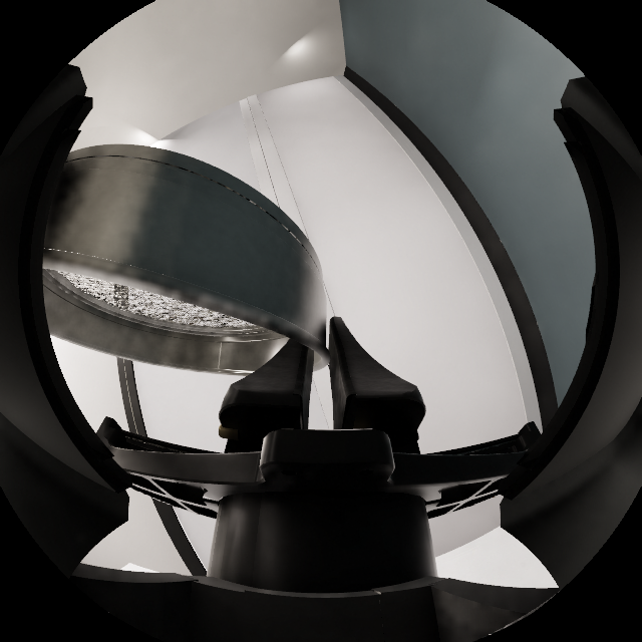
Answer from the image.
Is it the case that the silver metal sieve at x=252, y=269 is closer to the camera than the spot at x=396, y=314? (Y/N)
Y

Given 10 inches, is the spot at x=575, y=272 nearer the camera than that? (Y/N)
N

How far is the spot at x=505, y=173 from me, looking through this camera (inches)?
That's 21 inches.

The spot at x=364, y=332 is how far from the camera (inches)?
Its depth is about 31 inches.

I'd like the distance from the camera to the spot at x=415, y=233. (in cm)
I'd say 84 centimetres.

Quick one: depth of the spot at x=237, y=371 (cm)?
Looks like 21 centimetres.

